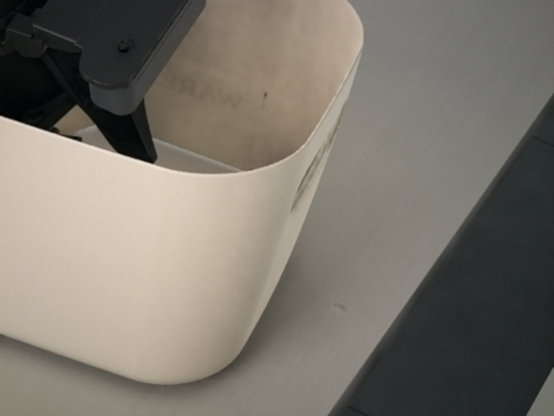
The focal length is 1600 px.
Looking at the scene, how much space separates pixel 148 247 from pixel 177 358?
75mm

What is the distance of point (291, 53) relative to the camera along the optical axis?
2.692ft

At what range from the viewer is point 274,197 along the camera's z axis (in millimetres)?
695

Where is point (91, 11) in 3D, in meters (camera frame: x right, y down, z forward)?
(-0.082, -0.086, 0.703)

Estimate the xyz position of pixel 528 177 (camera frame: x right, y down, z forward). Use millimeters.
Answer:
(338, -41, 2154)

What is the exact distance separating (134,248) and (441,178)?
0.27m

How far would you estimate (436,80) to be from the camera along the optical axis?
3.271 ft

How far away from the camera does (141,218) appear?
690 mm

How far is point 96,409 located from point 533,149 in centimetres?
151.9

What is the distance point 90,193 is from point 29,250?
0.184 feet

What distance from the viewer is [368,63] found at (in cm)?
100.0

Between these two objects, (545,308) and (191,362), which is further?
(545,308)

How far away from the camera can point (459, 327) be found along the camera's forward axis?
1.92m

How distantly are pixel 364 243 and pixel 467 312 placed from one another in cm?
108.7

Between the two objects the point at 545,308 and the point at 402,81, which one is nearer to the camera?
the point at 402,81

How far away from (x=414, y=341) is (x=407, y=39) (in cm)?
90.6

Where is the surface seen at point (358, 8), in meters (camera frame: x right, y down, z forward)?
(0.053, -0.130, 1.045)

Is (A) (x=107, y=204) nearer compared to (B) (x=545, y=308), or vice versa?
(A) (x=107, y=204)

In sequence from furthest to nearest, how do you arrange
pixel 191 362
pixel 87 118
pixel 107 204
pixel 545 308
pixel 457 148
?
pixel 545 308
pixel 457 148
pixel 87 118
pixel 191 362
pixel 107 204

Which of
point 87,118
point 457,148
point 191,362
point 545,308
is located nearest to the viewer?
point 191,362

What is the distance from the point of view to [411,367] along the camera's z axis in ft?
6.09

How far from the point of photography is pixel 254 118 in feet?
2.79

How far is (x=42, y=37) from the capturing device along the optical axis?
70.5cm
